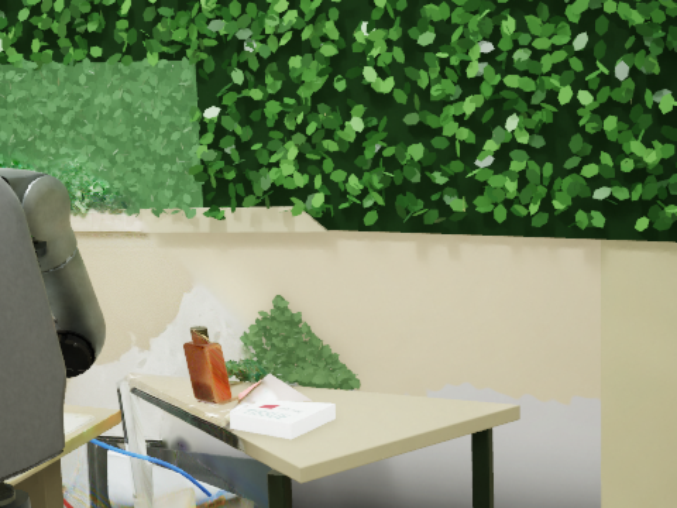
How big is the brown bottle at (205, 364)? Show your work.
True size ≈ 8.8 cm
Endpoints: (200, 337), (214, 403)
Size in pixels = √((214 − 200)² + (403 − 337)²) = 67 px
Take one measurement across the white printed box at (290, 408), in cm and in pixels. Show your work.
True size ≈ 11.9 cm
Endpoints: (239, 399), (335, 416)
Size in pixels = √((335 − 239)² + (416 − 399)²) = 97 px
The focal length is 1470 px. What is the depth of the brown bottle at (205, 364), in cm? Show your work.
Distance from the camera = focal length × true size / size in pixels = 1470 × 8.8 / 67 = 193.1 cm
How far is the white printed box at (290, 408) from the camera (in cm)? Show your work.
Distance from the camera = focal length × true size / size in pixels = 1470 × 11.9 / 97 = 180.3 cm
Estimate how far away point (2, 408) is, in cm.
136.8
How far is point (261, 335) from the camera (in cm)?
203.8
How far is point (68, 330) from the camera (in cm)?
158.6
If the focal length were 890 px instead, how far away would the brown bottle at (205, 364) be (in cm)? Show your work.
Distance from the camera = focal length × true size / size in pixels = 890 × 8.8 / 67 = 116.9 cm
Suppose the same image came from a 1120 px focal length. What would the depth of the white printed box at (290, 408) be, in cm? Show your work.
Distance from the camera = focal length × true size / size in pixels = 1120 × 11.9 / 97 = 137.4 cm
